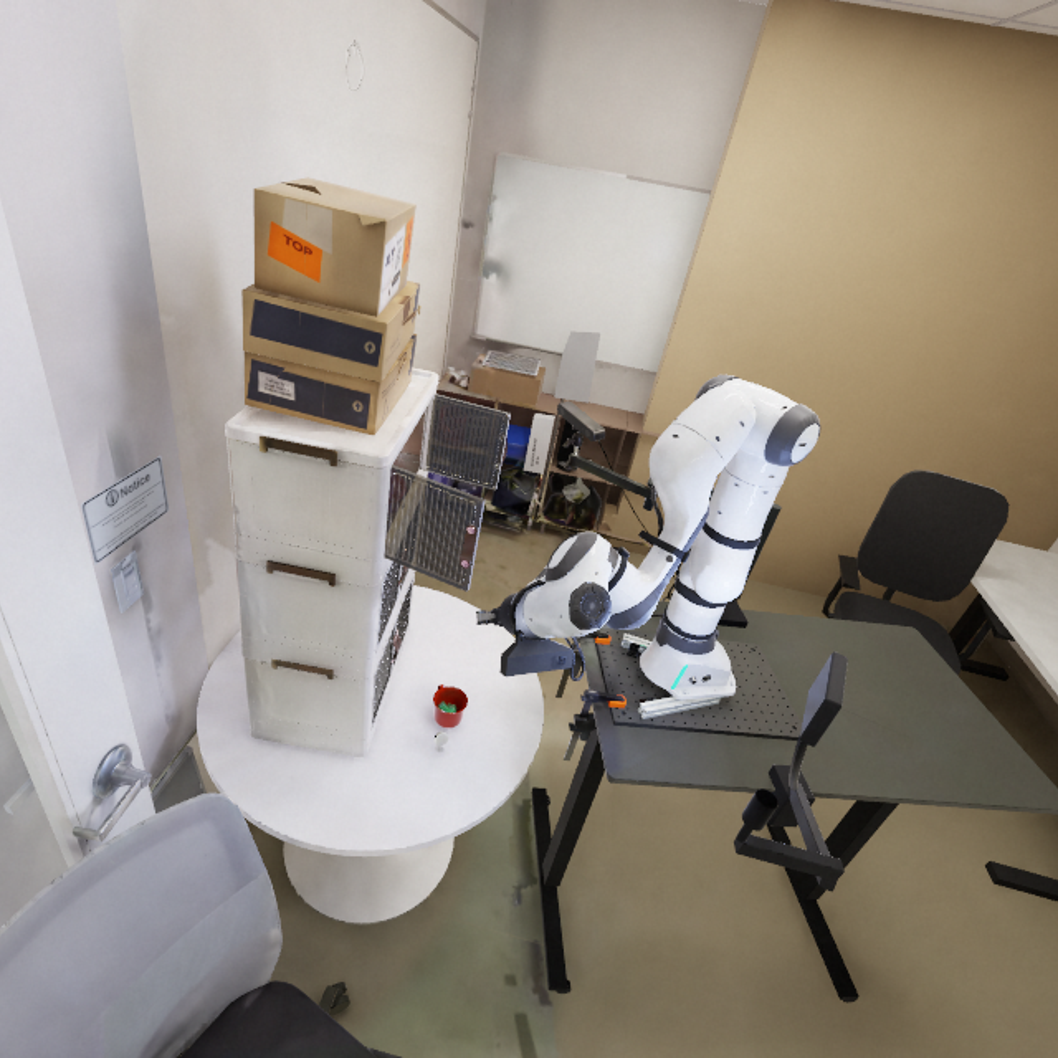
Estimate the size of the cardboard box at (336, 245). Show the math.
Physical size ≈ 29.1 cm
Opposite edges: (254, 226), (408, 262)
Size in pixels = √((408 - 254)² + (262 - 226)²) = 158 px
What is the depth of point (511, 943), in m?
1.861
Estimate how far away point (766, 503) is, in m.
1.151
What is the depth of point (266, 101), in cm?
132.4
